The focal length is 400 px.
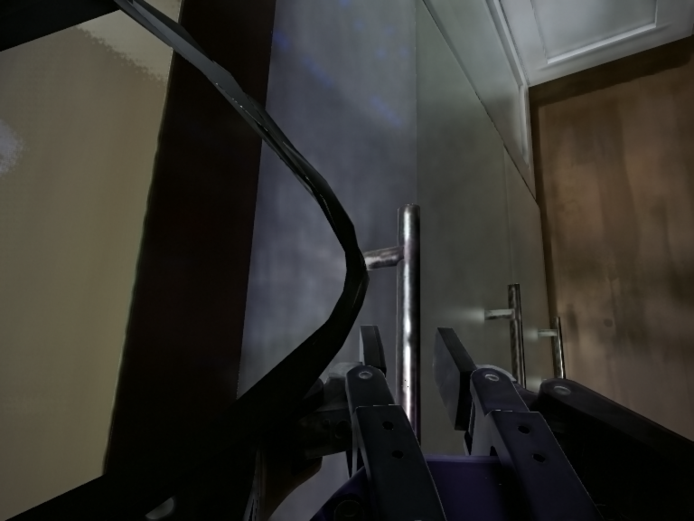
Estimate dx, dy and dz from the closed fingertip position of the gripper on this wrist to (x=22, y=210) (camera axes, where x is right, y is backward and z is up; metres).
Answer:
(-0.166, -0.009, 0.059)

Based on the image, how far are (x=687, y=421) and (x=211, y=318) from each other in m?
0.931

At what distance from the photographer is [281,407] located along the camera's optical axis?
0.043 meters

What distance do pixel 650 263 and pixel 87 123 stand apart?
967mm

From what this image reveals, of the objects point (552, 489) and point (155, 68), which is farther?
point (155, 68)

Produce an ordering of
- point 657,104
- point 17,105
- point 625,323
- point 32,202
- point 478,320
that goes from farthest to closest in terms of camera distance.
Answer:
point 657,104 > point 625,323 > point 478,320 > point 17,105 > point 32,202

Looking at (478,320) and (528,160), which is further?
(528,160)

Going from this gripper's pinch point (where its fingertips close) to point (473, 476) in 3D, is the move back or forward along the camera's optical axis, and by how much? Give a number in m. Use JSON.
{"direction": "back", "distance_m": 0.081}

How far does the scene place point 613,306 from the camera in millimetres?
823

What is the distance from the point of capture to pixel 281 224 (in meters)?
0.169

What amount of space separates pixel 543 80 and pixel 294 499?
0.954 meters

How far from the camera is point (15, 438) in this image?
0.414 feet

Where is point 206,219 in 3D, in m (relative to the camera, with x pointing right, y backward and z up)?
(-0.045, -0.127, 0.013)

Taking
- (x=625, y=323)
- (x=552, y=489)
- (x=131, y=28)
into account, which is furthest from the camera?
(x=625, y=323)

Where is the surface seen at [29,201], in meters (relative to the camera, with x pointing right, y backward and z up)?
(-0.137, -0.171, 0.026)

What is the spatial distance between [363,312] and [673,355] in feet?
2.713

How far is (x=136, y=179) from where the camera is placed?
11.8 centimetres

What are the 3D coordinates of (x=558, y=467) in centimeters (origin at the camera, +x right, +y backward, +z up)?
(4.2, -7.9, -4.1)

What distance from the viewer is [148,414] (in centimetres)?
10.5

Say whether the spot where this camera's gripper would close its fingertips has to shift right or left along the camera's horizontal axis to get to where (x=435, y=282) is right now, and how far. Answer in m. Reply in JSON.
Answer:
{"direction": "right", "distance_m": 0.043}

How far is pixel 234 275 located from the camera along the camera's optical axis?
0.133 m

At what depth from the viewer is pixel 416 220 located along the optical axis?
0.646 ft

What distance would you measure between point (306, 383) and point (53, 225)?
0.147 meters

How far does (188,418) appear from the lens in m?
0.114

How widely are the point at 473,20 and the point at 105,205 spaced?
0.578 meters

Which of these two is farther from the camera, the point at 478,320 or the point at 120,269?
the point at 478,320

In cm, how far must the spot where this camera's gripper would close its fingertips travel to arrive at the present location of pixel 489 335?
27.2
